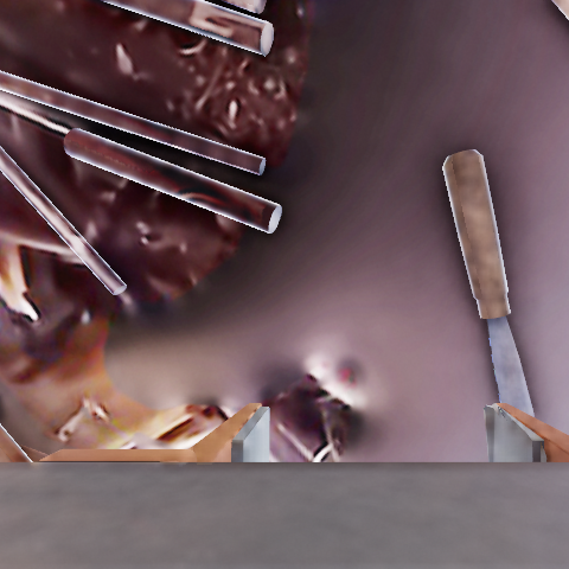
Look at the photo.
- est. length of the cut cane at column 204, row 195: 19 cm
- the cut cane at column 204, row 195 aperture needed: 2 cm
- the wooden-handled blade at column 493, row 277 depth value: 30 cm
